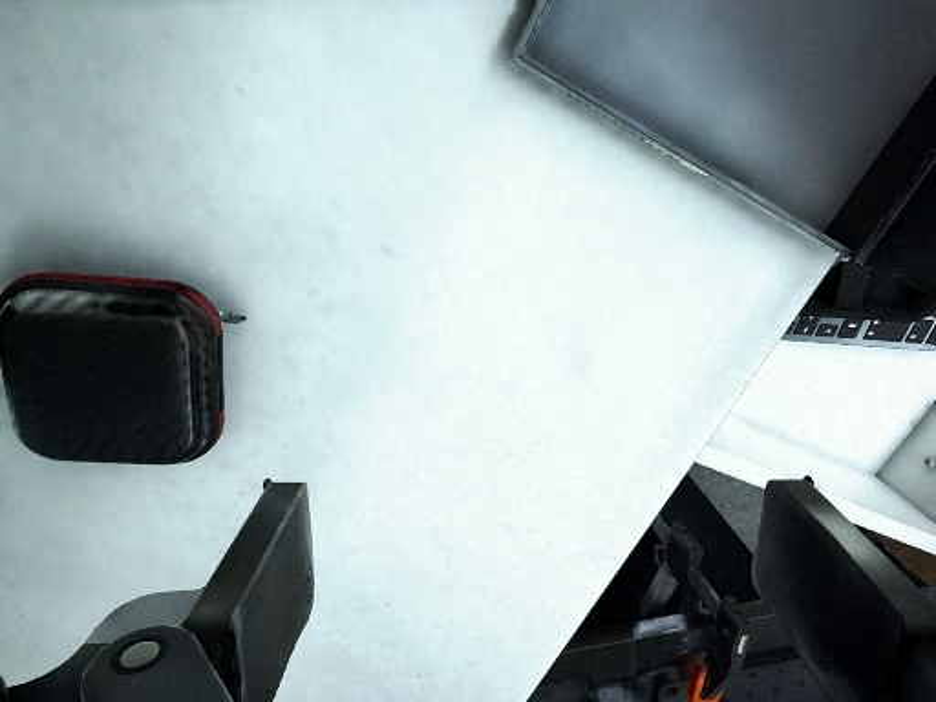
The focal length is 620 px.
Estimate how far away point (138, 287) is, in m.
0.214
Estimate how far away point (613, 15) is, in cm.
22.1
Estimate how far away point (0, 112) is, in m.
0.208
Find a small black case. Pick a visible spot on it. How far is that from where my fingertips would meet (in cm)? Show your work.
Where the fingertips would meet: at (530, 495), depth ~ 12.8 cm
Small black case: at (116, 406), depth ~ 22.0 cm
Forward = object depth - fingertip depth = 22.0 - 12.8 = 9.2 cm
Right of the fingertips ~ -13.8 cm
Down from the fingertips ~ -1.0 cm
Straight-line distance = sqrt(forward**2 + right**2 + down**2) = sqrt(9.2**2 + (-13.8)**2 + (-1.0)**2) = 16.6 cm
